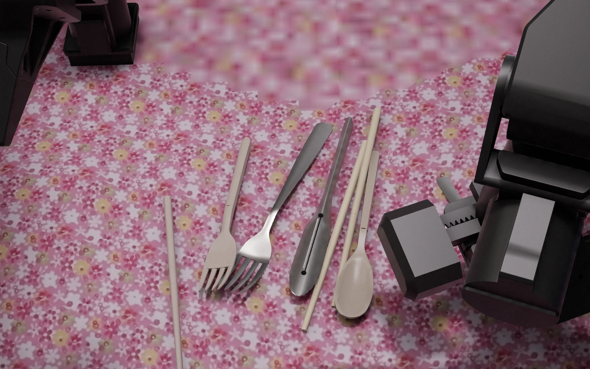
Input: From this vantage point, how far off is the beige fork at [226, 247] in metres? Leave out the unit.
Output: 0.792
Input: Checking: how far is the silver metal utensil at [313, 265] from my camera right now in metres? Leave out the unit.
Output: 0.776
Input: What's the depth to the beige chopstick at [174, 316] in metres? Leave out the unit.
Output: 0.760
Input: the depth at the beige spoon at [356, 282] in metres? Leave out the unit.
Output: 0.774
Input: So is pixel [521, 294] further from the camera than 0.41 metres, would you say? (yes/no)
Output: yes
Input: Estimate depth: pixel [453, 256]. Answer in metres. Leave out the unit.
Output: 0.676
